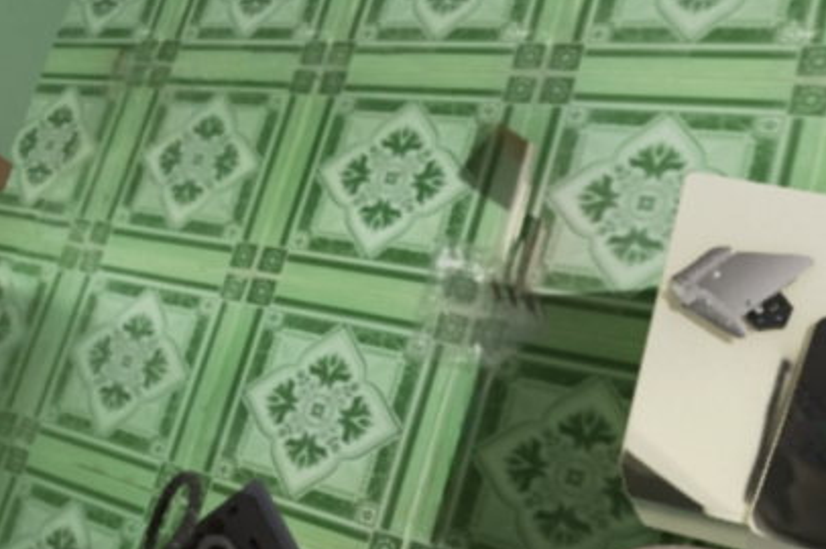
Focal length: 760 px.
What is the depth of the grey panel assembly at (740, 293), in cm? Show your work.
Actual span ≈ 6.2 cm
Opposite edges: (735, 337), (745, 252)
Apparent span = √((745 - 735)² + (337 - 252)²) = 86 px
Distance = focal length × actual span / apparent span = 760 × 6.2 / 86 = 54.8 cm
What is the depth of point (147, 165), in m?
1.110
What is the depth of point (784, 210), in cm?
52.7
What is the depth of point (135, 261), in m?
1.071
